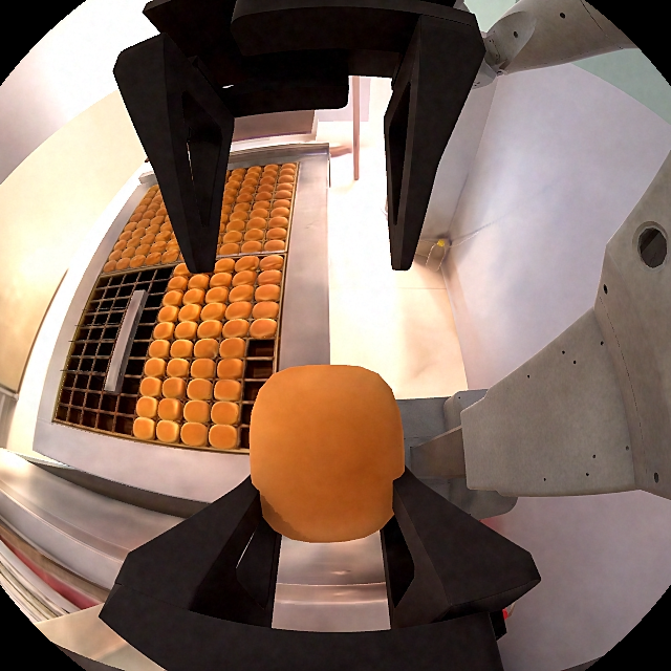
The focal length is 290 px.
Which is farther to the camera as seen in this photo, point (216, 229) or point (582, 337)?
point (582, 337)

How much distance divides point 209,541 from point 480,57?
136mm

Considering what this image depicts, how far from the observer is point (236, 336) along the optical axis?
607 millimetres

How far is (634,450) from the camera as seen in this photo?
0.130 meters

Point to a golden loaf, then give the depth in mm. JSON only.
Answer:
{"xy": [353, 423], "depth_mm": 74}

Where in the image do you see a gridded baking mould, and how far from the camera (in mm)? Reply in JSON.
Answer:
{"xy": [77, 388], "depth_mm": 549}

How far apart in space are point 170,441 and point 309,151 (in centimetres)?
108.3

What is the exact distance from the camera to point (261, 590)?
6.7 centimetres

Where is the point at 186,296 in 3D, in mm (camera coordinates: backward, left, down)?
(-657, 378, -99)

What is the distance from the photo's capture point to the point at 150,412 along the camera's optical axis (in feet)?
1.710

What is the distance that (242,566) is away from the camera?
73 millimetres

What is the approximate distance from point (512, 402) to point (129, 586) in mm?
438

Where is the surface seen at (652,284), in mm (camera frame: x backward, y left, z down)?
(-95, -190, -31)

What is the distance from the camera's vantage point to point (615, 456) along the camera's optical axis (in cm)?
15.4

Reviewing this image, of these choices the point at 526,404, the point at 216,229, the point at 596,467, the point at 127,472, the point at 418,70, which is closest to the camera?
the point at 418,70

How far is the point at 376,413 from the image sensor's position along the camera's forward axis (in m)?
0.077

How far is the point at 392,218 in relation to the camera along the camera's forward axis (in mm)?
90

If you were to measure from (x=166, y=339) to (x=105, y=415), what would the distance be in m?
0.265

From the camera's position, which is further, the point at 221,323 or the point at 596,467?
the point at 221,323
